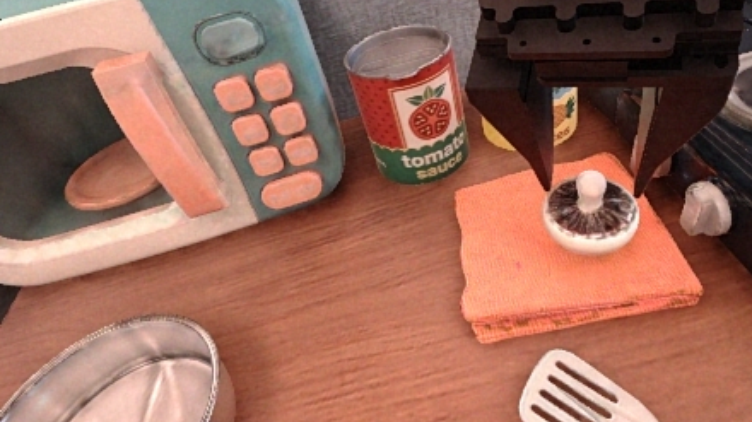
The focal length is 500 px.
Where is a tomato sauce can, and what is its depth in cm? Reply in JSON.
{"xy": [412, 151], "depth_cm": 30.6}
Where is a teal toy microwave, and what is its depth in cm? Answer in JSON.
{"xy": [111, 72], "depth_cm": 23.3}
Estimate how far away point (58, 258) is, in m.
0.298
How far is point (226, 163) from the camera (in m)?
0.288
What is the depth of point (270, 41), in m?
0.257
